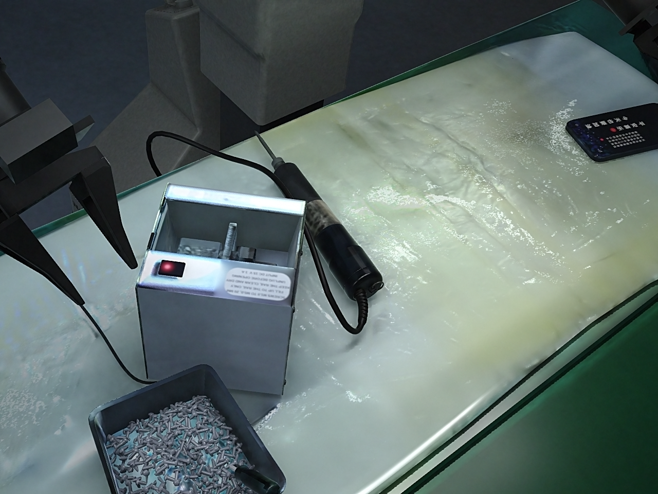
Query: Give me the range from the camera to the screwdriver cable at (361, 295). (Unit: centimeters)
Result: Approx. 79.1 cm.
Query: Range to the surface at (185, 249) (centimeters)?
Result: Approx. 70.1 cm.
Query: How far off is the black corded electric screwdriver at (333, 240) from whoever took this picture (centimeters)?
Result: Approx. 81.8 cm.
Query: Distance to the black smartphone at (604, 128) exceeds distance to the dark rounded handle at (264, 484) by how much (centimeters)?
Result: Approx. 46.7 cm.
